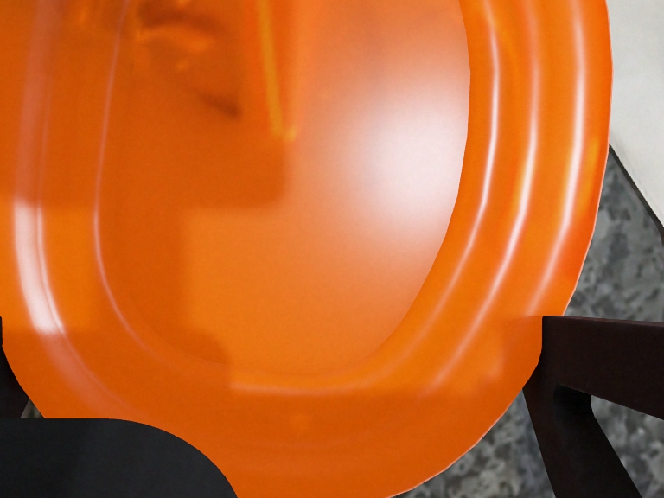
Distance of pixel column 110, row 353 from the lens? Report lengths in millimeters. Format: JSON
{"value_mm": 102}
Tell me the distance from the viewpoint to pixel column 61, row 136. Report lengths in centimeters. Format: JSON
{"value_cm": 10.1}
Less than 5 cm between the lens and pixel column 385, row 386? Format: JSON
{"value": false}
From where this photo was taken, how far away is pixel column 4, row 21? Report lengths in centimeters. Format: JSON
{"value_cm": 9.7}
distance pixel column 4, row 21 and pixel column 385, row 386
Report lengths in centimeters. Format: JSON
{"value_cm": 8.3}
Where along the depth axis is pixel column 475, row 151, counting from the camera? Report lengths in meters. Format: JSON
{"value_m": 0.100}
